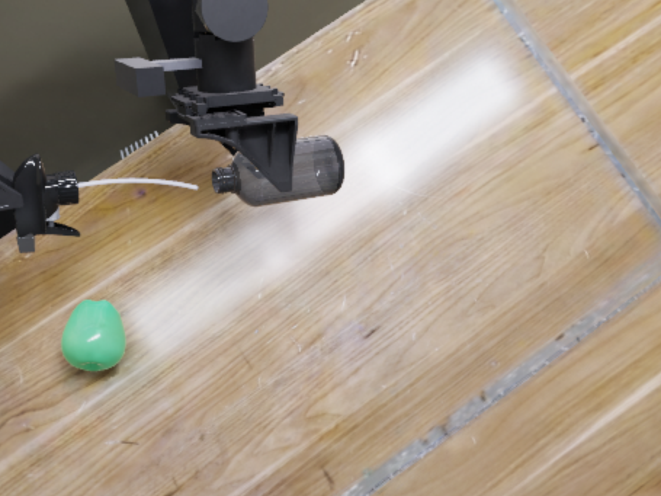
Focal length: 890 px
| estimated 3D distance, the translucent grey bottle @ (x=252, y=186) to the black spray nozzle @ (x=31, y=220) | 21.0 centimetres |
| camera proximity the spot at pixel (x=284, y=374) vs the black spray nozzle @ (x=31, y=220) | The black spray nozzle @ (x=31, y=220) |
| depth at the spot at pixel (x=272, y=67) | 106.5 centimetres |
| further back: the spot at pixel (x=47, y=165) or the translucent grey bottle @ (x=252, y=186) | The spot at pixel (x=47, y=165) |
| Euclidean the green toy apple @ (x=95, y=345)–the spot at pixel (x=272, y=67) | 38.8 centimetres |
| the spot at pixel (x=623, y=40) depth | 109.3 centimetres |
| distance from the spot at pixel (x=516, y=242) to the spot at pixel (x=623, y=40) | 28.5 centimetres |
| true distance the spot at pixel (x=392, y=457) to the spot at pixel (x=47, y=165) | 121.3 centimetres |
